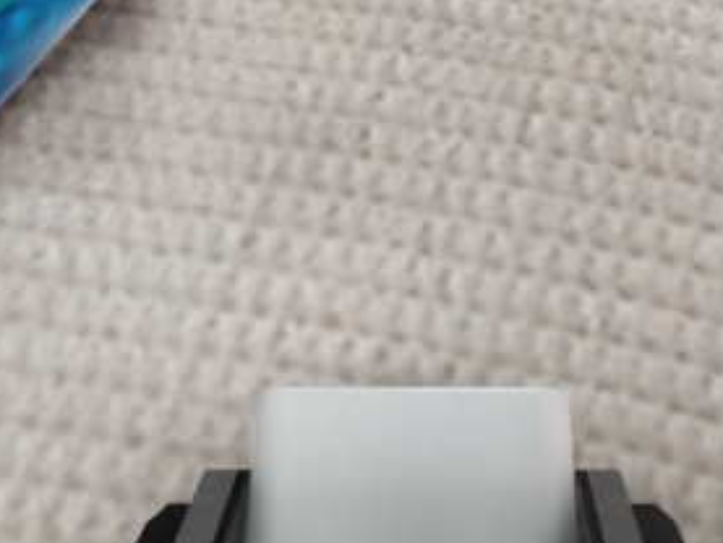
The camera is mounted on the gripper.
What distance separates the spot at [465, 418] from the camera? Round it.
0.15 m
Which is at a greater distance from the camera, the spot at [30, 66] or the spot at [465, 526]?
the spot at [30, 66]
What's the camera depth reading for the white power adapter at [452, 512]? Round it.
0.14 m
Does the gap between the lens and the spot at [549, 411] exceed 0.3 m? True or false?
false
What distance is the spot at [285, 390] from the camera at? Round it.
0.15 m
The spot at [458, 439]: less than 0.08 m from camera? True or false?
false
